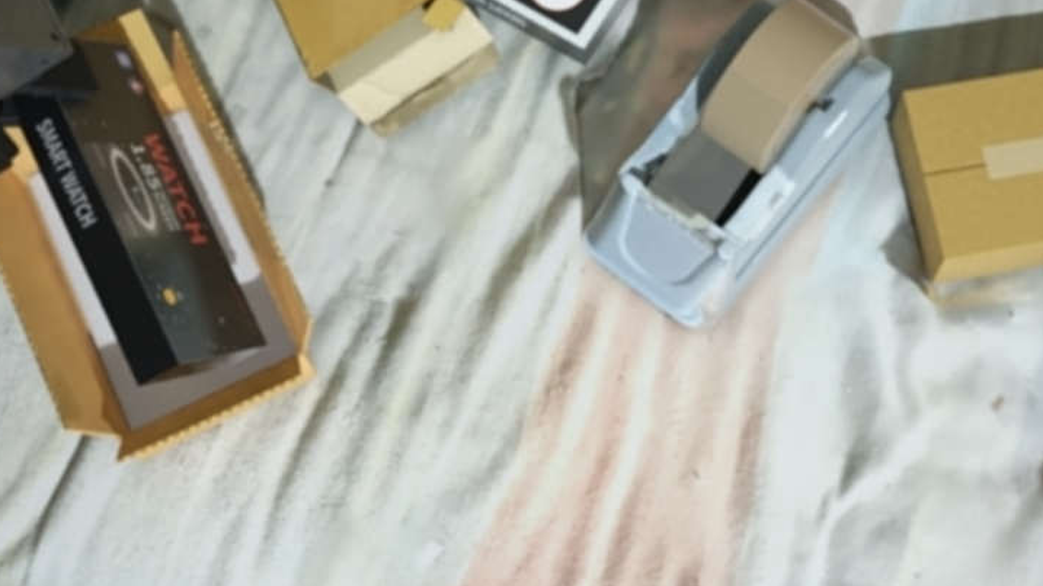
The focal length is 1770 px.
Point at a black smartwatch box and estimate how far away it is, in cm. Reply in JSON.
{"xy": [169, 262], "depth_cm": 97.4}
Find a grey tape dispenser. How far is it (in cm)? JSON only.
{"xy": [665, 252], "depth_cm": 110.2}
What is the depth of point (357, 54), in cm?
116.1
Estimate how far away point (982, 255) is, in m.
1.109
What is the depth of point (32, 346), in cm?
99.7
